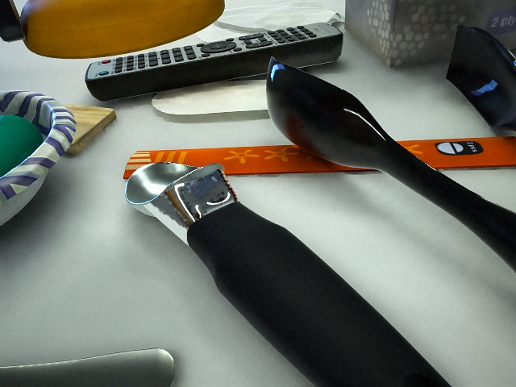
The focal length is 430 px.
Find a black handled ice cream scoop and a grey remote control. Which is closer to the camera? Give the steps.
Black handled ice cream scoop: at (260, 257), depth ≈ 14.9 cm
Grey remote control: at (98, 82), depth ≈ 31.2 cm
Compare the depths: 14.9 < 31.2
Answer: black handled ice cream scoop
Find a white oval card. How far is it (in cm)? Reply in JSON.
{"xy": [191, 98], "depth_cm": 31.6}
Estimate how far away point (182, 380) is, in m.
0.14
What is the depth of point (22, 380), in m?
0.14
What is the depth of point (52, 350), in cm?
15.7
